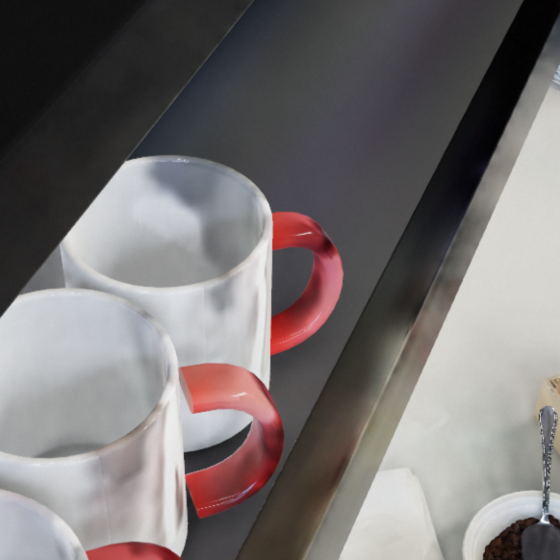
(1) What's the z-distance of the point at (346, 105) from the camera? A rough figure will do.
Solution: about 28 inches
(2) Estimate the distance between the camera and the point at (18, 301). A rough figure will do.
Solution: about 18 inches
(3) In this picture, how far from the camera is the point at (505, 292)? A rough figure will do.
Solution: about 61 inches
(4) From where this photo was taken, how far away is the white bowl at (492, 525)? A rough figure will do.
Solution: about 49 inches
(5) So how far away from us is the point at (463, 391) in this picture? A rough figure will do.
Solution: about 56 inches
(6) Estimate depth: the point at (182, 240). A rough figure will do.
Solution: about 22 inches
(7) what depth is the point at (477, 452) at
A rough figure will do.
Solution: about 54 inches
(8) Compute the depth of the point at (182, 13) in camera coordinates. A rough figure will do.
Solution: about 9 inches
